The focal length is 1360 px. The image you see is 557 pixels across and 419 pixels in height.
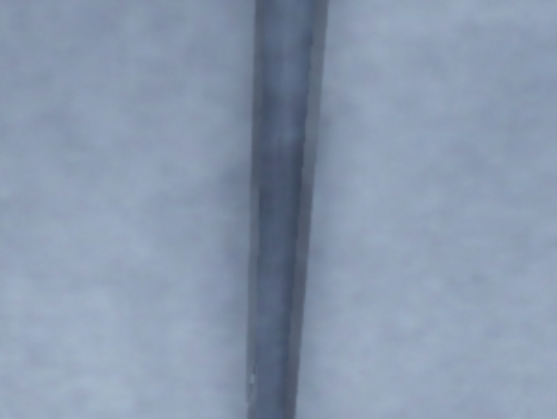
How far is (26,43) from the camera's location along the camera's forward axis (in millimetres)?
147

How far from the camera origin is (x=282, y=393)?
0.563ft

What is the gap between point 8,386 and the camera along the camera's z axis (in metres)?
0.164

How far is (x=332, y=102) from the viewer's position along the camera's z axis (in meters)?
0.152

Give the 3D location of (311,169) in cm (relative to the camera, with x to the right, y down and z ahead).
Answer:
(0.4, -0.5, 15.5)

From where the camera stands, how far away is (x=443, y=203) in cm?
15.8

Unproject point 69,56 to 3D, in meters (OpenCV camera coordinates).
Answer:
(-0.023, -0.017, 0.148)

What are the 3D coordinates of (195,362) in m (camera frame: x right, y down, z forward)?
(-0.010, 0.019, 0.164)

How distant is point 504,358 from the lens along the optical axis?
16.7 centimetres

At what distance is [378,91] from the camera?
152mm

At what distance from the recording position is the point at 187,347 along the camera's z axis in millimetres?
163

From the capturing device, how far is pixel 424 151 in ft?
0.509
